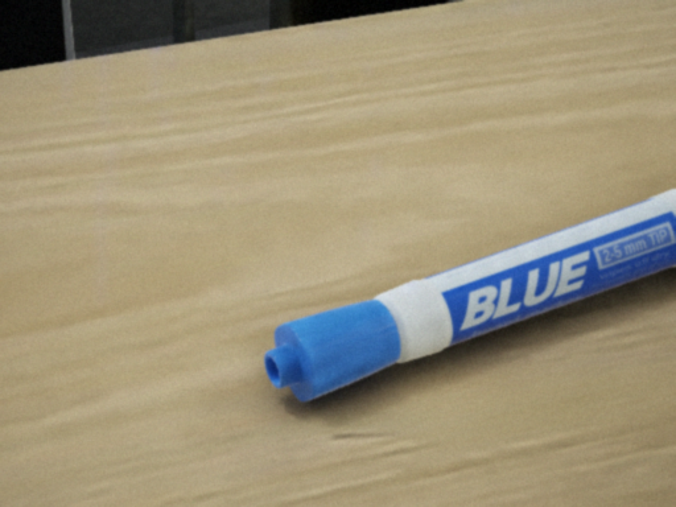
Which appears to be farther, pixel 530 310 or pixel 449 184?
pixel 449 184

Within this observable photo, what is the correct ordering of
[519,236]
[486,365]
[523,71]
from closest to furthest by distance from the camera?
[486,365], [519,236], [523,71]

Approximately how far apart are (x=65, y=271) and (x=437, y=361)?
92 millimetres

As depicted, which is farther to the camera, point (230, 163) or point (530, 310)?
point (230, 163)

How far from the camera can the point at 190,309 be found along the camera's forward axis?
1.495 ft

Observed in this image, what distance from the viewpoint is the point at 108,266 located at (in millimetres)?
468

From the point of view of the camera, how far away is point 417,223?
48.4 centimetres

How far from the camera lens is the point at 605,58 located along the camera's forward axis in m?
0.545

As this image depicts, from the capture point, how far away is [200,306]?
0.456 metres

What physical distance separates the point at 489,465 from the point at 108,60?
184 millimetres

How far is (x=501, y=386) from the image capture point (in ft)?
1.434

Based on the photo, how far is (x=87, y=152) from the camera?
19.86 inches

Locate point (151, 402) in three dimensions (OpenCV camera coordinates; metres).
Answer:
(-0.041, 0.033, 0.430)

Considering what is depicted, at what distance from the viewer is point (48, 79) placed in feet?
1.741

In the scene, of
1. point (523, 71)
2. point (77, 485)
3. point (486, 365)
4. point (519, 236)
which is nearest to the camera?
point (77, 485)

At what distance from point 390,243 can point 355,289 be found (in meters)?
0.020

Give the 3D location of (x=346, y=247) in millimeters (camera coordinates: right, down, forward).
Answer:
(2, -1, 475)

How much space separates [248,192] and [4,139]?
0.068 meters

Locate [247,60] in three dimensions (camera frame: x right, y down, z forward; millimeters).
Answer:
(-25, -53, 541)

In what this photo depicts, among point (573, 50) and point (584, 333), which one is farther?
point (573, 50)

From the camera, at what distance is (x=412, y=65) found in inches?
21.28

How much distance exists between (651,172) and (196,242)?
0.120 m

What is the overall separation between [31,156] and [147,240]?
47 mm
